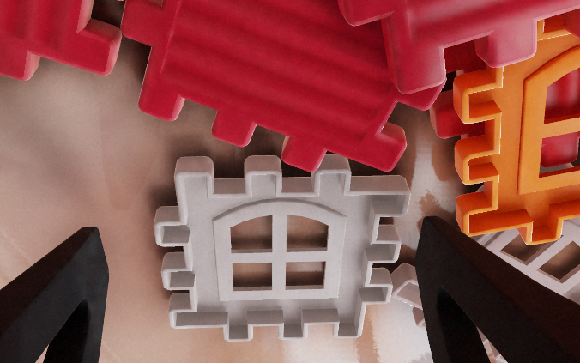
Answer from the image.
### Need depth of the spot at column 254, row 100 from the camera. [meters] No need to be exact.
0.10

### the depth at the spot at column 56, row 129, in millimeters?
110

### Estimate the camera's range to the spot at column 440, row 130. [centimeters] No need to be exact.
11

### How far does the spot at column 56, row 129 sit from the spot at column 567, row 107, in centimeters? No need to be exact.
10

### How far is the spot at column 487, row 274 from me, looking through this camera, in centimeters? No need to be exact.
9

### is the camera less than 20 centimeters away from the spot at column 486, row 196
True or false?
True

